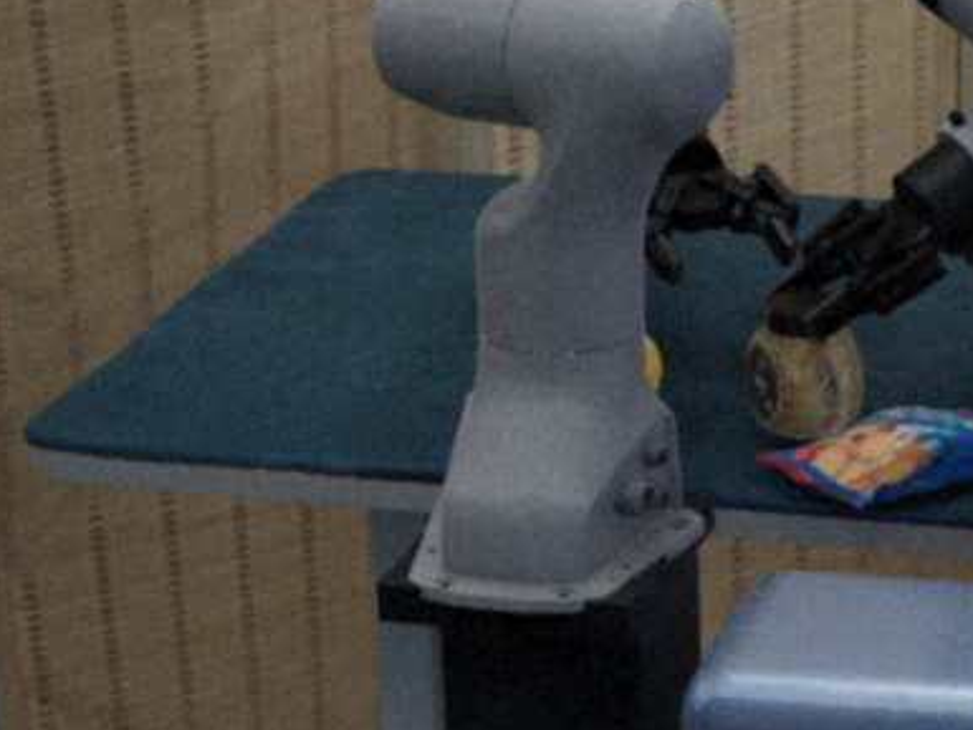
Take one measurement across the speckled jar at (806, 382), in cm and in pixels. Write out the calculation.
Real span ≈ 8.8 cm
Edge pixels: (748, 382), (864, 382)
Span in pixels = 864 - 748 = 116 px
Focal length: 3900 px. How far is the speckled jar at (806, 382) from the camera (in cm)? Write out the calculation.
Depth = focal length * real span / span in pixels = 3900 * 8.8 / 116 = 295.9 cm
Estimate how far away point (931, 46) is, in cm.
361.0
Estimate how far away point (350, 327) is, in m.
3.084
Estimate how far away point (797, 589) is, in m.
2.491
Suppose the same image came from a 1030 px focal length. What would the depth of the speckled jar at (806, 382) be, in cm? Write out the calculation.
Depth = focal length * real span / span in pixels = 1030 * 8.8 / 116 = 78.1 cm
